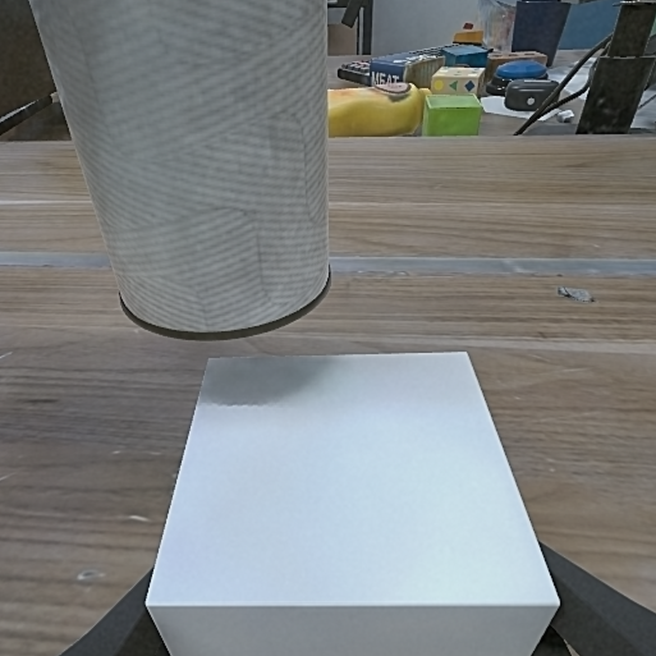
(1) depth from camera for the white cube seen at <304, 618>
Solution: 79 millimeters
(2) Which is further off, the surface at <608, 73> or the white string spool seen at <171, 37>?
Solution: the surface at <608, 73>
(3) Along the viewing direction, how far away is the surface at <205, 42>?
Solution: 74 millimeters
(4) Of the surface at <641, 207> and the surface at <427, 528>, which is a longer way from the camera?
Solution: the surface at <641, 207>
(5) What is the depth value of the surface at <518, 574>?
Solution: 81 millimeters
(6) distance from camera to the surface at <533, 568>?
Solution: 82 millimeters
